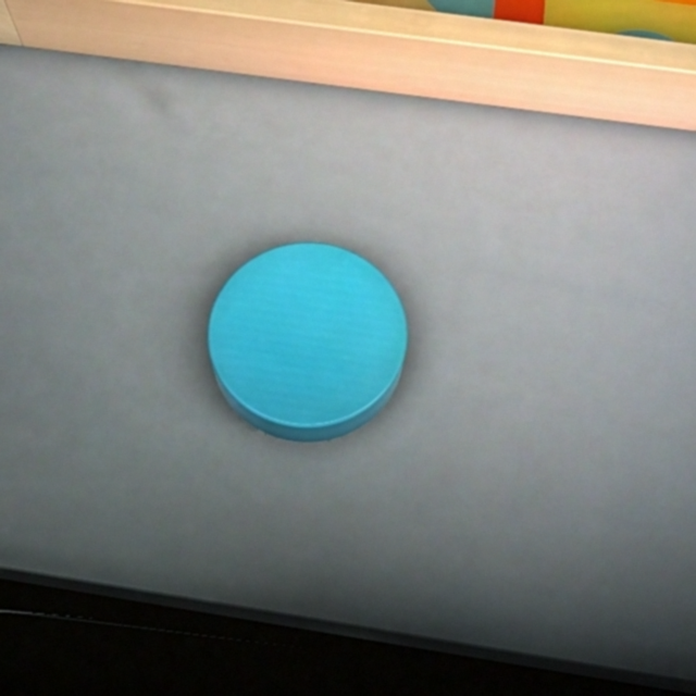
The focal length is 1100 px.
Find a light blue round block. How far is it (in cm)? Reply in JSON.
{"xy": [340, 358], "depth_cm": 28.1}
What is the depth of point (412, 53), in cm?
30.6
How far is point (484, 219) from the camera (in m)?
0.313
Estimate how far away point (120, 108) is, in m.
0.322
